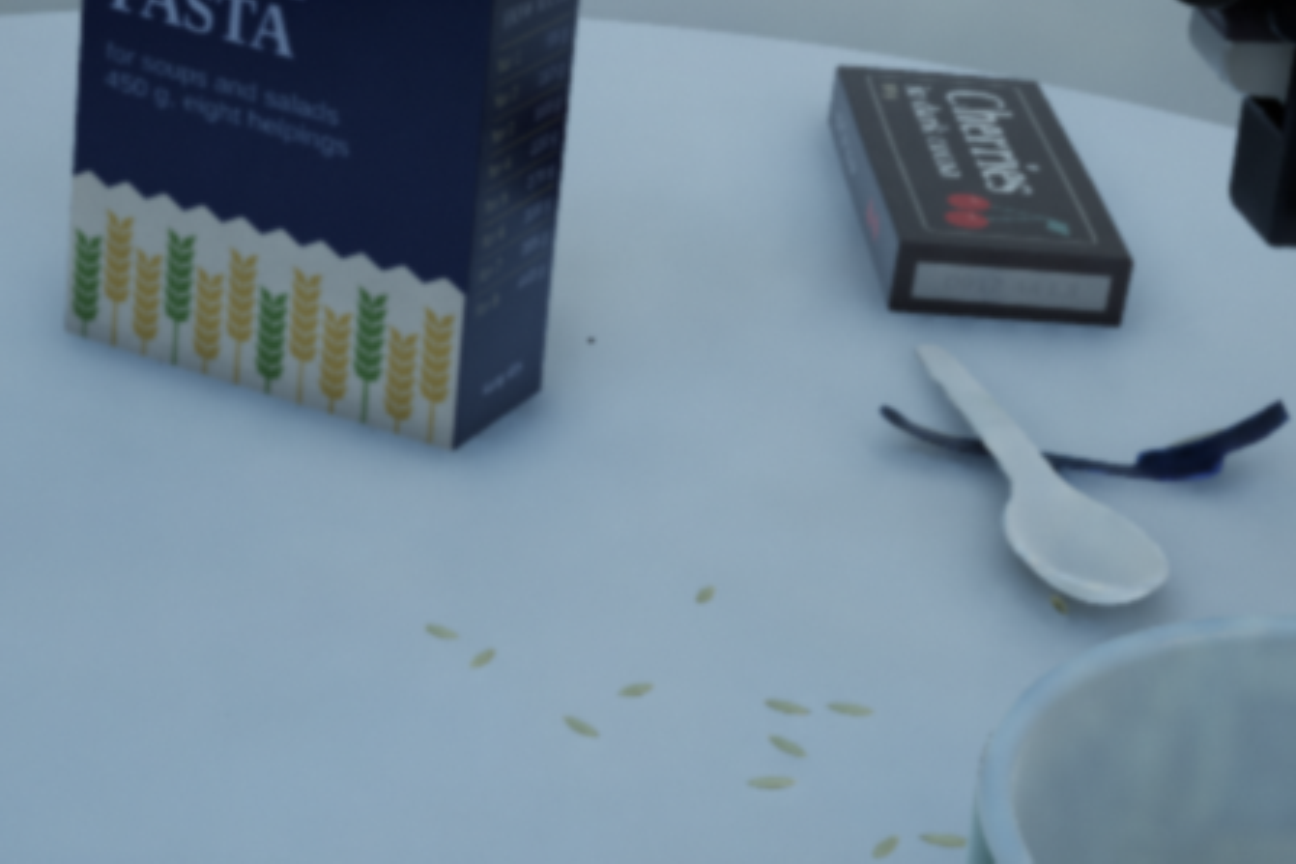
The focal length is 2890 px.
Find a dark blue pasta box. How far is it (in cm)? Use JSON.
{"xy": [387, 227], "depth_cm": 64.2}
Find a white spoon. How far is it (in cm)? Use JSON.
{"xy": [1123, 558], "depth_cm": 62.3}
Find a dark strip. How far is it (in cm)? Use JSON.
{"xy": [1198, 453], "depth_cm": 68.0}
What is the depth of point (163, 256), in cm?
67.3
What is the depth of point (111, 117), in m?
0.669
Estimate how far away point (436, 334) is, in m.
0.644
